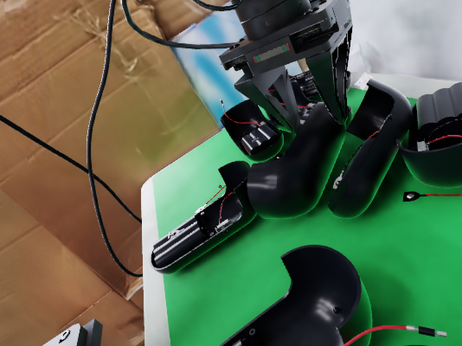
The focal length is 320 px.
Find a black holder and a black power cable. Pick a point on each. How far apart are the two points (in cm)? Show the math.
Black holder: at (260, 137), depth ≈ 40.5 cm
Black power cable: at (45, 145), depth ≈ 33.7 cm
Difference across the image ≈ 23.2 cm
Depth difference = 40.5 - 33.7 = 6.8 cm
Total distance = sqrt(difference across the image^2 + depth difference^2) = sqrt(23.2^2 + 6.8^2) = 24.2 cm
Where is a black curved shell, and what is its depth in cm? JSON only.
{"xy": [297, 171], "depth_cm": 26.0}
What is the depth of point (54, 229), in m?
0.585
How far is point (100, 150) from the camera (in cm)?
55.3
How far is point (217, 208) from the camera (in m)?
0.353
